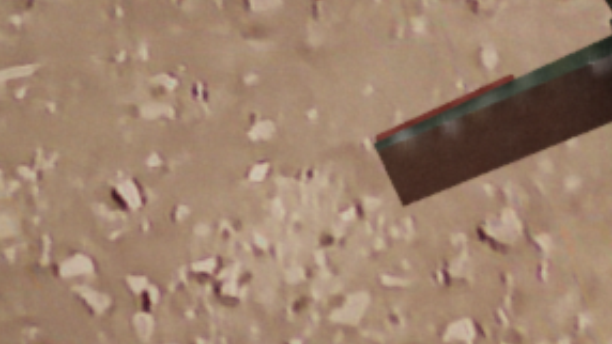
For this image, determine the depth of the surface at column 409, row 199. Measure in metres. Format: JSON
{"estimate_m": 0.454}
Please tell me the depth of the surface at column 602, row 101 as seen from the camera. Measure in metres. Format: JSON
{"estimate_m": 0.442}
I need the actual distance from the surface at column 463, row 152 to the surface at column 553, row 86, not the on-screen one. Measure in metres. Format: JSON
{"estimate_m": 0.031}
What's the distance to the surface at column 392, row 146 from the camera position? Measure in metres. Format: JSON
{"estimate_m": 0.438}
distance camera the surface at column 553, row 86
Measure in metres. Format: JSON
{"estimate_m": 0.435}
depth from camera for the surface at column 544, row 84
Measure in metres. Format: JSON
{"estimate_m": 0.434}
